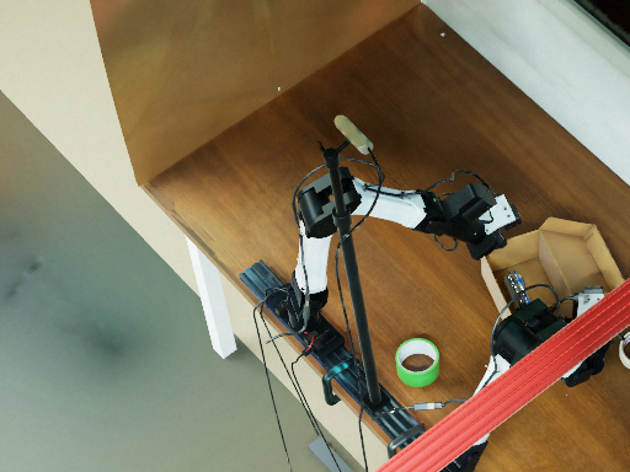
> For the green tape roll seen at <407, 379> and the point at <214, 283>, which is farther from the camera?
point at <214, 283>
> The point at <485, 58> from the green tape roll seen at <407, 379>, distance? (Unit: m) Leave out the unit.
0.90
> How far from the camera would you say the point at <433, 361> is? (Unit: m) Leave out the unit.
4.47
